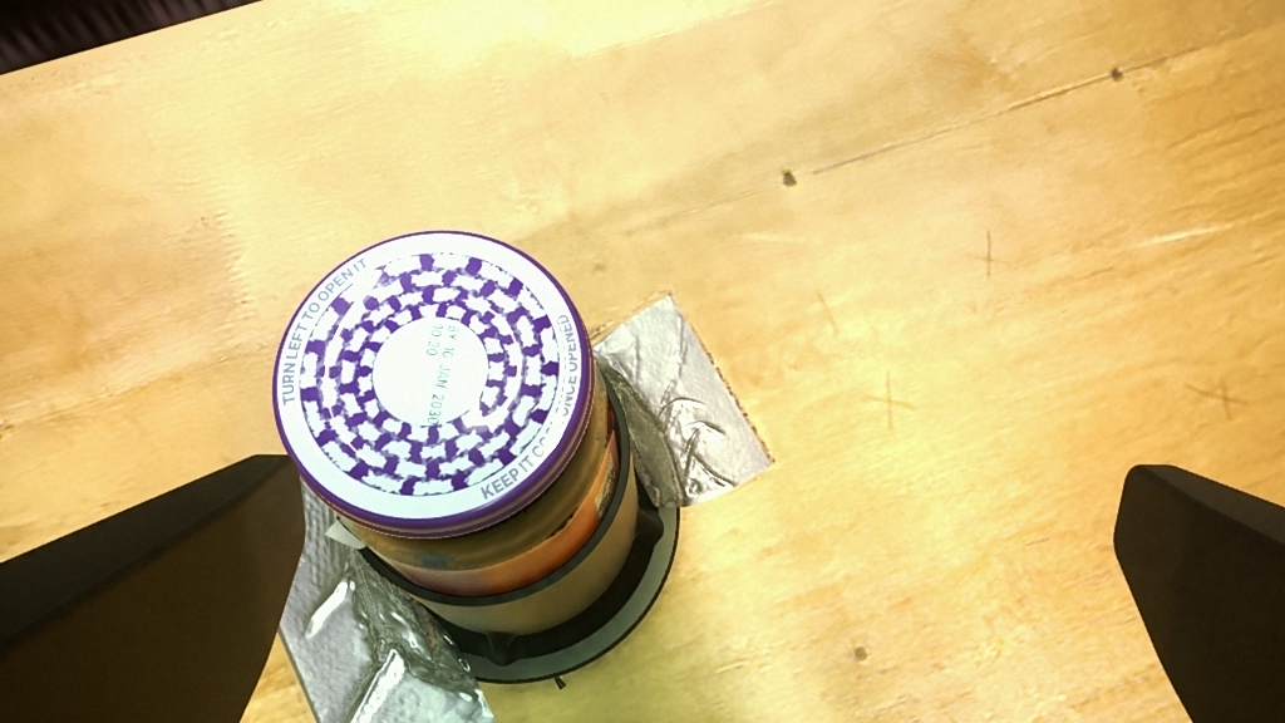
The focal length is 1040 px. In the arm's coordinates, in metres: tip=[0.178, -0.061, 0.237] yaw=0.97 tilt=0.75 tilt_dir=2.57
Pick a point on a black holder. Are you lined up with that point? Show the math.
Black holder: pixel (638, 557)
Spot straight below the gripper: (679, 675)
Offset right in the image: about -0.013 m
Offset up in the image: about 0.035 m
Image right, in the arm's axes = (cos(yaw), sin(yaw)) = (cos(0.97), sin(0.97)) = (0.565, 0.825)
Image up, in the arm's axes = (-sin(yaw), cos(yaw)) = (-0.825, 0.565)
Move = offset right * image right + offset up * image up = -0.013 * (0.565, 0.825) + 0.035 * (-0.825, 0.565) = (-0.036, 0.009) m
Target = tip + move = (0.178, -0.061) + (-0.036, 0.009) = (0.142, -0.052) m
Distance to move = sqrt((-0.036)^2 + 0.009^2) = 0.037 m
Lined up (within 0.02 m)? 0.037 >= 0.02, so no
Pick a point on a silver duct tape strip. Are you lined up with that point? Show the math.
Silver duct tape strip: pixel (673, 372)
Spot straight below the gripper: (679, 675)
Offset right in the image: about -0.002 m
Offset up in the image: about 0.100 m
Image right, in the arm's axes = (cos(yaw), sin(yaw)) = (cos(0.97), sin(0.97)) = (0.565, 0.825)
Image up, in the arm's axes = (-sin(yaw), cos(yaw)) = (-0.825, 0.565)
Move = offset right * image right + offset up * image up = -0.002 * (0.565, 0.825) + 0.100 * (-0.825, 0.565) = (-0.084, 0.055) m
Target = tip + move = (0.178, -0.061) + (-0.084, 0.055) = (0.094, -0.006) m
Distance to move = sqrt((-0.084)^2 + 0.055^2) = 0.100 m
Lined up (within 0.02 m)? 0.100 >= 0.02, so no
